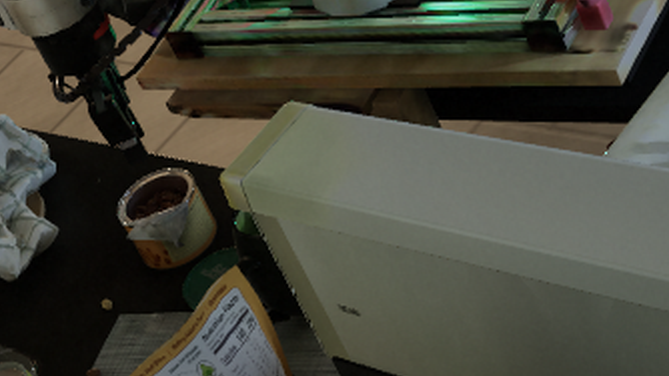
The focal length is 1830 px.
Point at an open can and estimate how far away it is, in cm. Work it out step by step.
Location: (153, 239)
Edge pixels: (130, 238), (203, 200)
Size in the image = √((203 - 130)² + (238 - 200)²) = 82 px
Real size ≈ 8.6 cm
Distance from the camera = focal length · real size / size in the image = 1830 · 8.6 / 82 = 191.9 cm
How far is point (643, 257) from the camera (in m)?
0.94
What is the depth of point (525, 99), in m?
2.05
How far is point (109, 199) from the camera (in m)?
2.00
